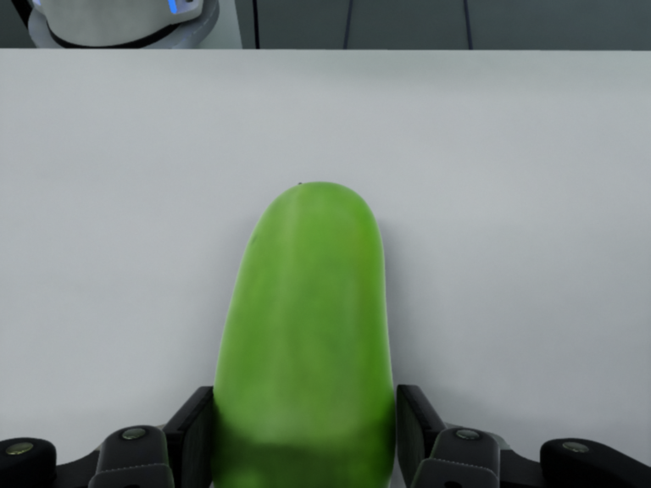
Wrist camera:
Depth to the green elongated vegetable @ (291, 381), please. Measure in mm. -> 117 mm.
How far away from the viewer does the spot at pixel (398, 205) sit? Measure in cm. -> 21.1 cm.
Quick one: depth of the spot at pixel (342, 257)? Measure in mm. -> 140 mm.
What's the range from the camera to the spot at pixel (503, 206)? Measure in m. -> 0.210 m.
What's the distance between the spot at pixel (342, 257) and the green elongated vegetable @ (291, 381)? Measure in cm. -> 4.0 cm.
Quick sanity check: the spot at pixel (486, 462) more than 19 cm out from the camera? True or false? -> False.
